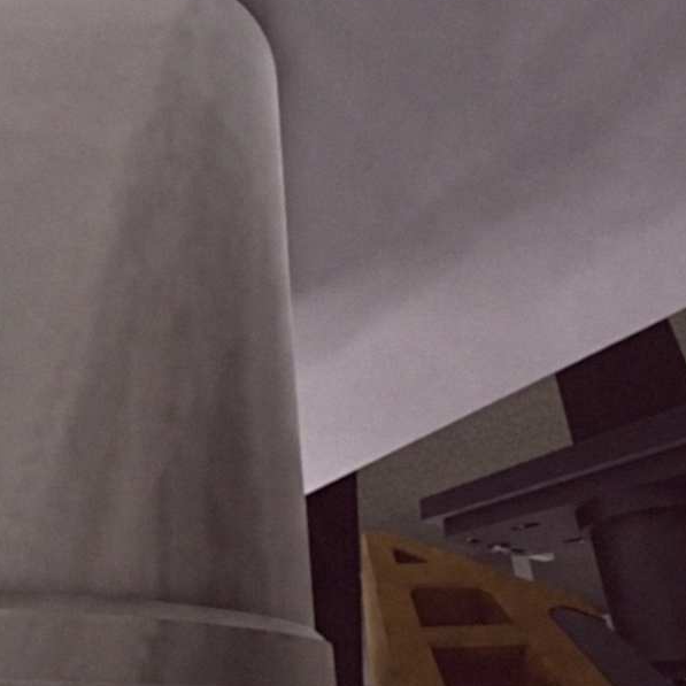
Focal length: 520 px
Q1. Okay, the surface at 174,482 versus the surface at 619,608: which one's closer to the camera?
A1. the surface at 174,482

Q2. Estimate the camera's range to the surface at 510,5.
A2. around 8.6 cm

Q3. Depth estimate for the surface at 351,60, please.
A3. around 9.2 cm

